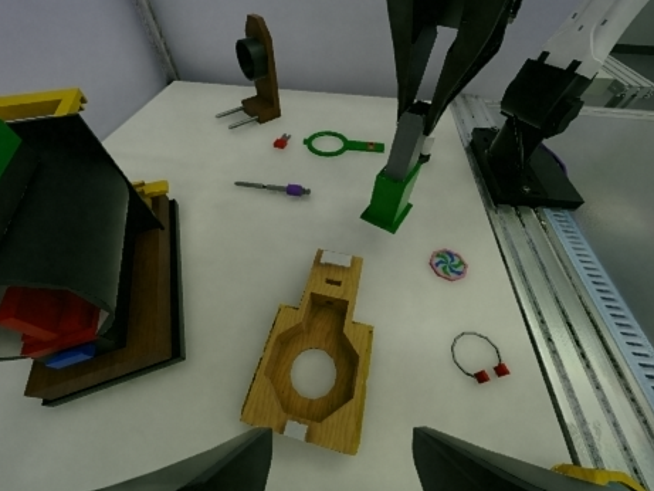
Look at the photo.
Question: Work out how far the octagonal swirl disc located at (454, 266) is from the surface at (328, 339). Give it in cm.
Answer: 19.2 centimetres.

Question: Depth to the surface at (361, 122), please. Give it in cm.
Answer: 55.8 centimetres.

Question: I'm trying to tell which is farther from the camera, the sleeve located at (392, 205) or the surface at (297, 280).
Answer: The surface at (297, 280).

Question: What distance is the octagonal swirl disc located at (454, 266) from the camera at? Give it in cm.
Answer: 33.7 centimetres.

Question: Does the green ring located at (346, 145) sit beyond the 30 centimetres mark from the camera? True or false?
Answer: True.

Question: Checking: how far is the surface at (328, 339) from my camera right now? Give it in cm.
Answer: 27.8 centimetres.

